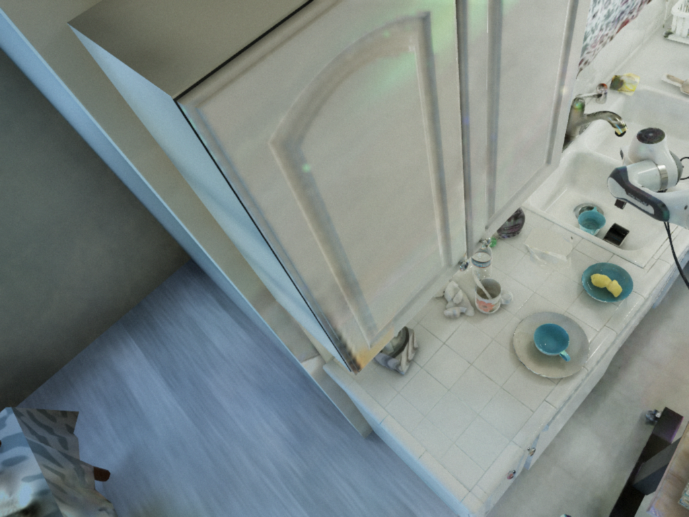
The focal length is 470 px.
depth to the point at 528,399: 1.39 metres
depth to the cabinet door near 328,176: 0.63 metres
sensor-to-point at 453,126 distance: 0.78 metres
distance camera to the white flowered mug near 491,284: 1.55 metres
sensor-to-crumpled white sheet near 459,299 distance: 1.59 metres
shallower of the point at 455,210 and the striped tissue box near 408,344: the point at 455,210
nearest pick (the flat beige packaging near 539,243, the point at 270,41): the point at 270,41
